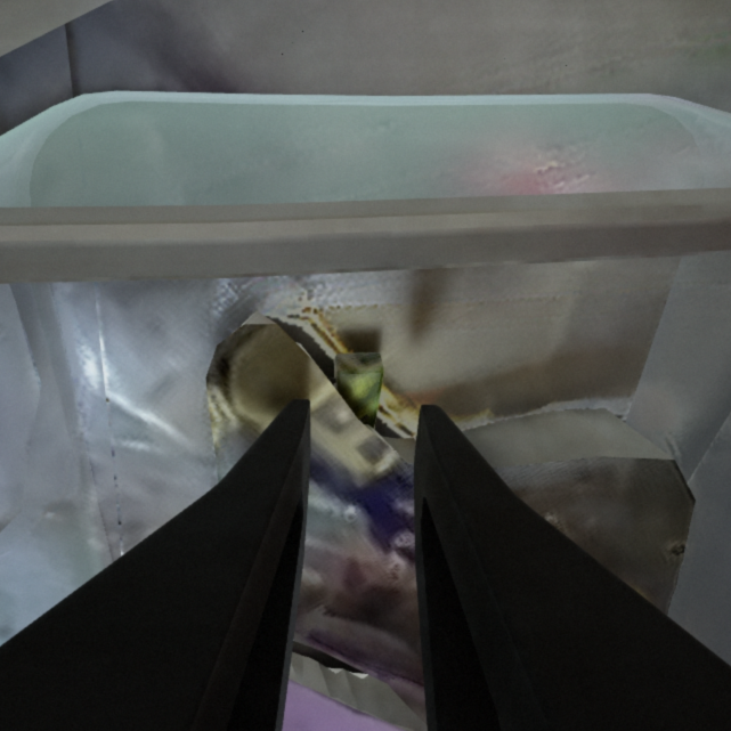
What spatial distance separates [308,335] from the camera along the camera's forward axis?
12.4 centimetres

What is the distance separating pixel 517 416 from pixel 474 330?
0.081 feet

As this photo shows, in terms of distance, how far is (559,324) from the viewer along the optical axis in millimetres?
130

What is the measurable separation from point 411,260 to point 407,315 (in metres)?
0.08

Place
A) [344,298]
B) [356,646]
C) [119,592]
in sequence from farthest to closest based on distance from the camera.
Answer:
1. [356,646]
2. [344,298]
3. [119,592]

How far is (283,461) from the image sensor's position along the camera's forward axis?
86 millimetres

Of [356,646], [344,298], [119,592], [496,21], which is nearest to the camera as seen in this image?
[119,592]

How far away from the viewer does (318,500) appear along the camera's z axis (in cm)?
13.3

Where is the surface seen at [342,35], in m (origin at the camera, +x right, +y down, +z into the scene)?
(-0.003, -0.046, 0.096)

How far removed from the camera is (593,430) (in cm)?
13.2

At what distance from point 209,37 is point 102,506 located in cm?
9.4

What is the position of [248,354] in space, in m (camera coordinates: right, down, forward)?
(-0.018, -0.002, 0.109)

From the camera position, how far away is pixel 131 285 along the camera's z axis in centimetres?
11.3

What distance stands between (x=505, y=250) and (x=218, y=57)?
0.233 ft

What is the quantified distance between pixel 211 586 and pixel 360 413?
6.9 cm

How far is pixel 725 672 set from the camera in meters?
0.05

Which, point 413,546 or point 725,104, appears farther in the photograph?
point 413,546

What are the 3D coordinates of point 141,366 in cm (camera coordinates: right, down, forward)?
(-4.0, 0.0, 12.3)

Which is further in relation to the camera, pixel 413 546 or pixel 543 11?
pixel 413 546

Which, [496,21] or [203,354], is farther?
[203,354]

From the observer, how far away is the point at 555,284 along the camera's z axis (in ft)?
0.41

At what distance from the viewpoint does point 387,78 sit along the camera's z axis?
100mm

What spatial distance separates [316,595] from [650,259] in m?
0.09
